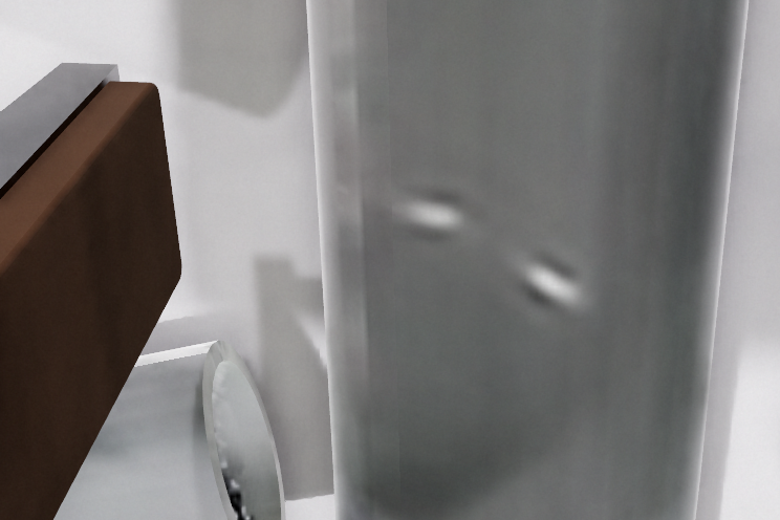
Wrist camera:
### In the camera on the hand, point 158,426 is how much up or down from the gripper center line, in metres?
down 0.026 m

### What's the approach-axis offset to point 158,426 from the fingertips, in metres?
approximately 0.008 m

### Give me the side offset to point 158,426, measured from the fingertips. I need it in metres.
left 0.031 m

